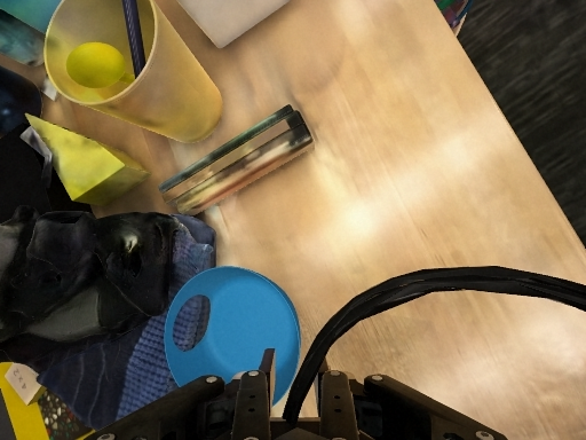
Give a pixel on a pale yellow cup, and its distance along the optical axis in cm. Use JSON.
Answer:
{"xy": [137, 62], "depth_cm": 22.4}

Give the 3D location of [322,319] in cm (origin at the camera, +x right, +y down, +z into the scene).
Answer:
(2.6, 8.9, 27.7)

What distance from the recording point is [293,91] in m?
0.301

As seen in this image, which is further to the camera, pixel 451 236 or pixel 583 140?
pixel 583 140

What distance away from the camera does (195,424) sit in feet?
0.447

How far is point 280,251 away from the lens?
29.2cm

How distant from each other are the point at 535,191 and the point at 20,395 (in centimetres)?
53.7

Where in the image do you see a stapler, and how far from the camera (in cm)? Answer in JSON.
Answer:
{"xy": [242, 150], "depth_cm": 28.2}

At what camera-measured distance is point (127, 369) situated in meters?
0.276

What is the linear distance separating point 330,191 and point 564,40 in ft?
4.762

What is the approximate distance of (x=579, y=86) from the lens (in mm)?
1117

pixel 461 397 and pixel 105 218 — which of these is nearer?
pixel 461 397

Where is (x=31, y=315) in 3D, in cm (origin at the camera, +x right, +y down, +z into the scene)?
(-22.9, 8.4, 26.9)

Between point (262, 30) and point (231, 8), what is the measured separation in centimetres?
3.8

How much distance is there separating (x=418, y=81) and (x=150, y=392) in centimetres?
36.2

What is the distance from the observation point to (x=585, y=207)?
3.537ft

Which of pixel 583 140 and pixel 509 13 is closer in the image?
pixel 583 140

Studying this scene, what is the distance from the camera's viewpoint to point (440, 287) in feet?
0.359

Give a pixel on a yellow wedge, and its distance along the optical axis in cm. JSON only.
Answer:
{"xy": [82, 177], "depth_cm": 31.1}

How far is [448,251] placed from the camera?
25.5 centimetres
